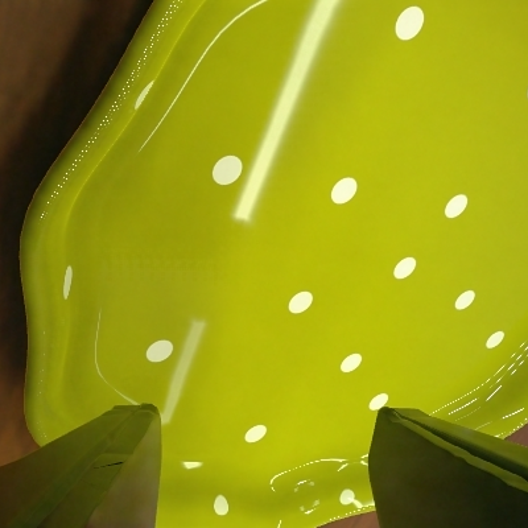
From the end effector fingertips to the surface at (374, 405) it is 13.8 cm.
Measured against the claw, the surface at (470, 69) lies right.
Relative to the end effector, the surface at (479, 118) falls on the right.
For the fingertips to be even with the surface at (479, 118), the arm must advance 9.2 cm.
